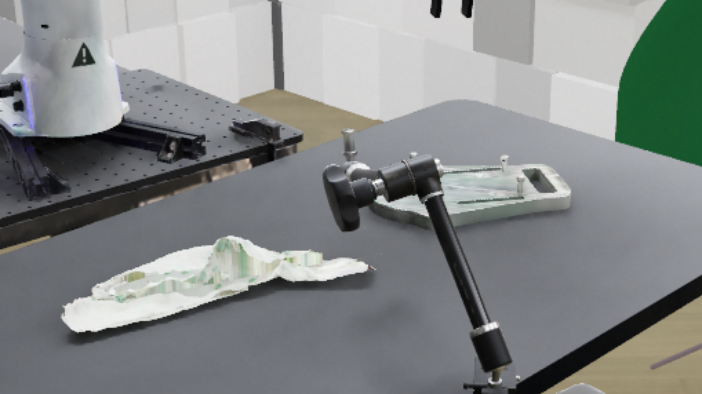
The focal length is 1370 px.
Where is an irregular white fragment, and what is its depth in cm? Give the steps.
Position in the image: (167, 274)
Edge pixels: (62, 306), (310, 250)
Size in the image = √((310 − 62)² + (306 − 250)²) = 254 px
Physical size ≈ 31.3 cm
Depth = focal length × physical size ÷ size in the image = 1370 × 31.3 ÷ 254 = 168.8 cm
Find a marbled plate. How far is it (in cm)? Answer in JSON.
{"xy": [477, 200], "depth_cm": 189.3}
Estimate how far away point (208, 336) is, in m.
1.564
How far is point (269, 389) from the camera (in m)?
1.459
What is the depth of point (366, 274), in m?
1.717
